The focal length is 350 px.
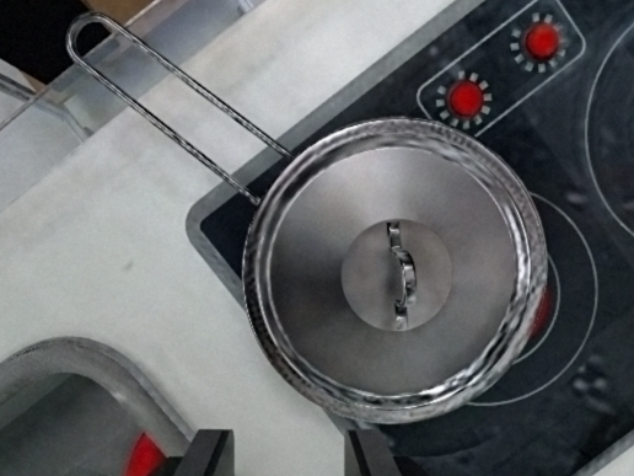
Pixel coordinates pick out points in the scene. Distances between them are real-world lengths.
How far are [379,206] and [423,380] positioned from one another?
0.195ft

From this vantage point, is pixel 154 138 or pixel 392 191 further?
pixel 154 138

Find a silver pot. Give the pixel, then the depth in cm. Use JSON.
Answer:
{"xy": [98, 75], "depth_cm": 9.8}

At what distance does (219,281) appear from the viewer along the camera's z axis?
139 millimetres

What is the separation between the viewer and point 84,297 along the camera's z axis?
134 millimetres

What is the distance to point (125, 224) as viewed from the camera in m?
0.135

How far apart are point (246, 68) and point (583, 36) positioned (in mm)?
133

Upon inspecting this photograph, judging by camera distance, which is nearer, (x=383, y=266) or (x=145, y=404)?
(x=383, y=266)

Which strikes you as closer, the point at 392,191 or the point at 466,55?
the point at 392,191

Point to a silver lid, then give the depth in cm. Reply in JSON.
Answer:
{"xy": [379, 309], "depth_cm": 11.0}

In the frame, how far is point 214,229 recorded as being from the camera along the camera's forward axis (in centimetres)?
13.4

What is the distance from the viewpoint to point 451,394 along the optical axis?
0.375ft

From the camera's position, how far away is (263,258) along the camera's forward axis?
10.7 centimetres

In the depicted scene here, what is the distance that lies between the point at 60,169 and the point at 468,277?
0.156 m

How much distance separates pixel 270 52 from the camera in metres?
0.138

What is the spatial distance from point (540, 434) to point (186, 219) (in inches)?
6.79

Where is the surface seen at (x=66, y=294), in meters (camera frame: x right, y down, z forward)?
(-0.102, 0.023, 0.134)

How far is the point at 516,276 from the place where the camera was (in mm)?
117

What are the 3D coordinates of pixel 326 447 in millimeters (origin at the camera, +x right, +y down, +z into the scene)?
(3, 89, 146)
